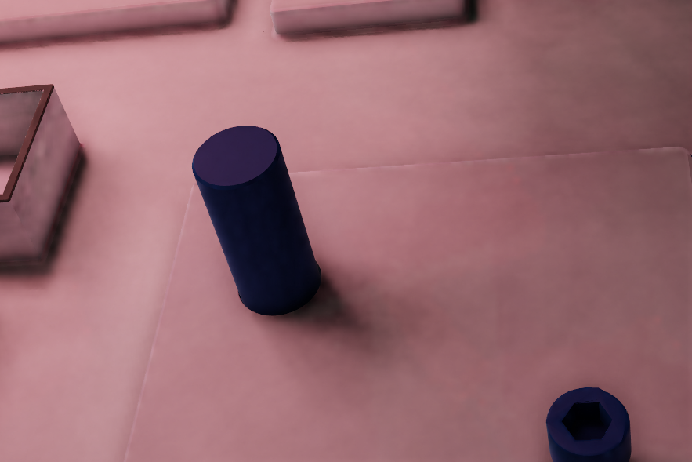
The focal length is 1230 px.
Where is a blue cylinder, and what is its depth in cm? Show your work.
Location: (231, 187)
Edge pixels: (217, 234), (299, 207)
Span in the image = sqrt((299 - 217)^2 + (234 - 207)^2) = 86 px
Physical span: about 1.6 cm
Distance from the camera = focal length * physical span / span in the image = 1230 * 1.6 / 86 = 22.9 cm
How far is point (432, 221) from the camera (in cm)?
24.8
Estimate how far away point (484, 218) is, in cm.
24.6
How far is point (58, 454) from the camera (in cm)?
24.4
